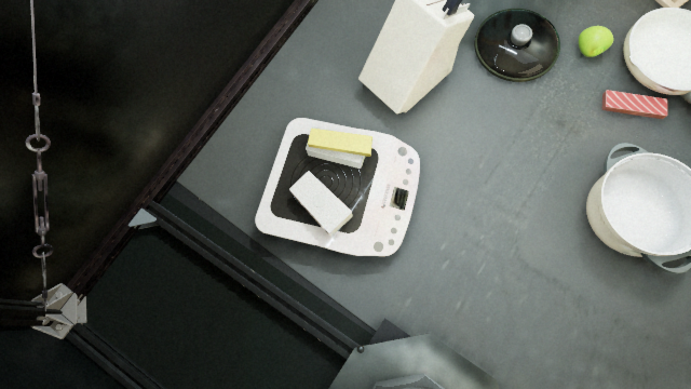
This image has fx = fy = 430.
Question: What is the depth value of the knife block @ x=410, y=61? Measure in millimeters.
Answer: It's about 514 mm away.

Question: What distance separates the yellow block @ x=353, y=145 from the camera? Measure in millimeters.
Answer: The depth is 510 mm.

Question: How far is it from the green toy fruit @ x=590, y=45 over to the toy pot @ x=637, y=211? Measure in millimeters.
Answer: 221 mm or so.

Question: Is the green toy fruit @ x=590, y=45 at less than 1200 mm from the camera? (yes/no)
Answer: Yes.

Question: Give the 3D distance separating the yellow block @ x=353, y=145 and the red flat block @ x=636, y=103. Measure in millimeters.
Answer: Roughly 374 mm.

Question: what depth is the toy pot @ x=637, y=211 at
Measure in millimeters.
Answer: It's roughly 526 mm from the lens.

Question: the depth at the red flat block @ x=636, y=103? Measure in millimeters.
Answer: The red flat block @ x=636, y=103 sits about 558 mm away.

